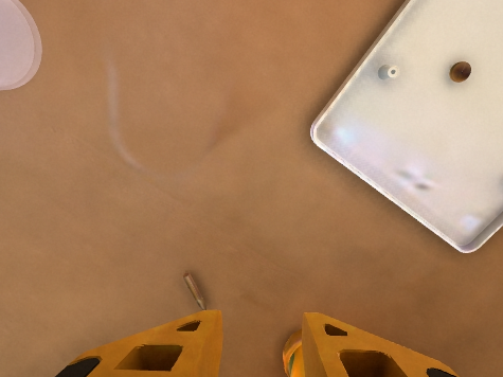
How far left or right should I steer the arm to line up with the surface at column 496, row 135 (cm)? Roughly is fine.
11 centimeters right
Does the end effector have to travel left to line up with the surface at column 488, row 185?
nope
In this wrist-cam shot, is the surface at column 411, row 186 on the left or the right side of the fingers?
right
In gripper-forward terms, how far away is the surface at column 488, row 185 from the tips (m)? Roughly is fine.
approx. 0.08 meters
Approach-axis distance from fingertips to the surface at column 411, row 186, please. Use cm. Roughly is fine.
approx. 7 centimeters
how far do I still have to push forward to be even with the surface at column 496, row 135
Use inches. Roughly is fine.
approx. 3 inches
